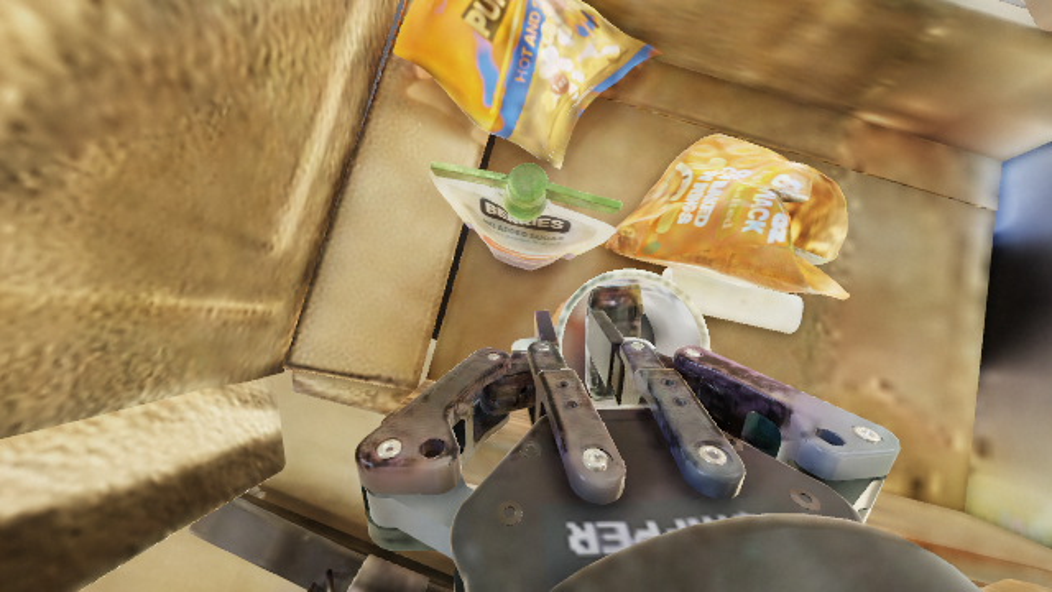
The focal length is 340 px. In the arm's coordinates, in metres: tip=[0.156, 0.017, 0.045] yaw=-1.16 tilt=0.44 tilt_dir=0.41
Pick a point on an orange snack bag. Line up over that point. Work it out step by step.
Orange snack bag: pixel (740, 185)
Spot straight below the gripper: (551, 328)
Gap right in the image ≈ 0.097 m
Gap up in the image ≈ 0.077 m
Image right, in the arm's axes = (cos(yaw), sin(yaw)) = (cos(-1.16), sin(-1.16)) = (0.399, -0.917)
Image up, in the arm's axes = (-sin(yaw), cos(yaw)) = (0.917, 0.399)
Move = gap right · image right + gap up · image up = 0.097 · (0.399, -0.917) + 0.077 · (0.917, 0.399) = (0.109, -0.058) m
Goal = tip + move = (0.156, 0.017) + (0.109, -0.058) = (0.265, -0.041) m
Distance to move = √(0.109² + (-0.058)²) = 0.123 m
Lined up before the move (within 0.02 m)? 0.123 ≥ 0.02, so no
